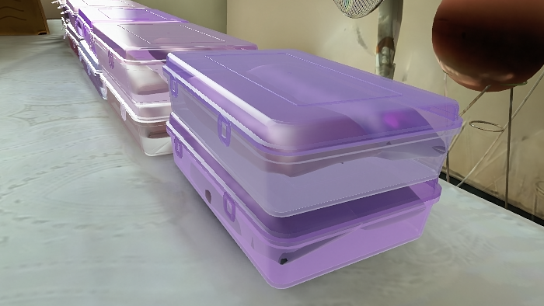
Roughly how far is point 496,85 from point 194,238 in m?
1.072

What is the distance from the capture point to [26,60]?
21.57 inches

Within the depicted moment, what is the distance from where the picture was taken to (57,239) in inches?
7.64

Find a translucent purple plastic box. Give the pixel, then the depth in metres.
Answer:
(326, 144), 0.138 metres

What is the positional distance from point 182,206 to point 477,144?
58.81 inches

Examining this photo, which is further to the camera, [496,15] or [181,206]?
[496,15]

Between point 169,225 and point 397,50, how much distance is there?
169.0 cm

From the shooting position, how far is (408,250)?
19.9cm

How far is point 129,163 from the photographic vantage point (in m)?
0.274

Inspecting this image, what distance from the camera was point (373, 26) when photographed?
1801 millimetres

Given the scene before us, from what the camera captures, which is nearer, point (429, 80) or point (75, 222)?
point (75, 222)

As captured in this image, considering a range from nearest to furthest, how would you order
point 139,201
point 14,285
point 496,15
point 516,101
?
point 14,285
point 139,201
point 496,15
point 516,101

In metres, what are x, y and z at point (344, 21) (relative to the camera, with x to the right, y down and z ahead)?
(0.364, -0.659, 1.952)

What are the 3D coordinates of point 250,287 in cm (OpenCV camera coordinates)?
(-0.9, 5.8, 16.9)

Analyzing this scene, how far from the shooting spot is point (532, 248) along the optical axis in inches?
8.15

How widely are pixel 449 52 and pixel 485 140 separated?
0.559m

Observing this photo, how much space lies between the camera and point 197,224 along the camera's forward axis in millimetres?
210

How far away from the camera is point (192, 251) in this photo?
0.190m
